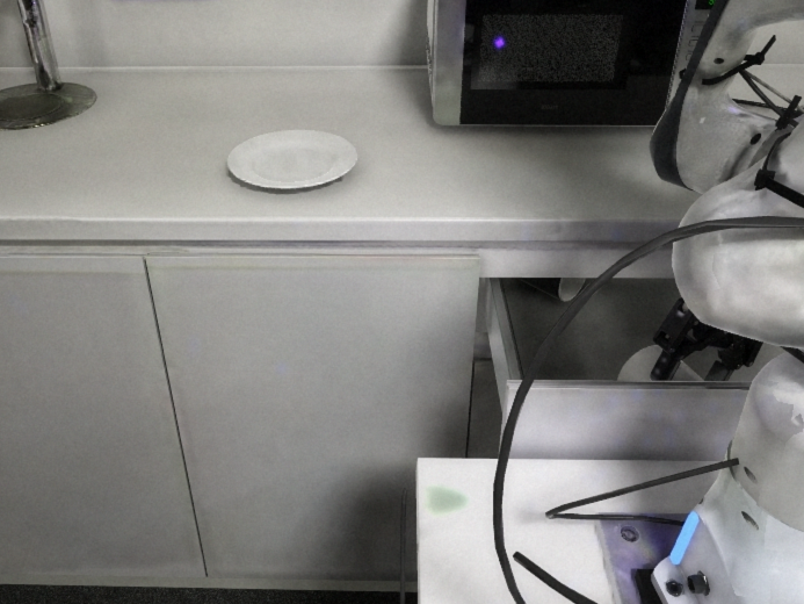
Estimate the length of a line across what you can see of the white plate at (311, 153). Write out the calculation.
Real size ≈ 18.8 cm
Edge pixels: (227, 159), (357, 159)
Apparent size = 357 - 227 = 130 px
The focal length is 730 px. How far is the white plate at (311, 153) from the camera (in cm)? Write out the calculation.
Distance = focal length * real size / apparent size = 730 * 18.8 / 130 = 105.6 cm
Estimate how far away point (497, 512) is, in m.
0.49
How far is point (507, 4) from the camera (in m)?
1.07
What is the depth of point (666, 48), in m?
1.09
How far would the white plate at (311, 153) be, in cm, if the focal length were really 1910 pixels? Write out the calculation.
Distance = focal length * real size / apparent size = 1910 * 18.8 / 130 = 276.2 cm
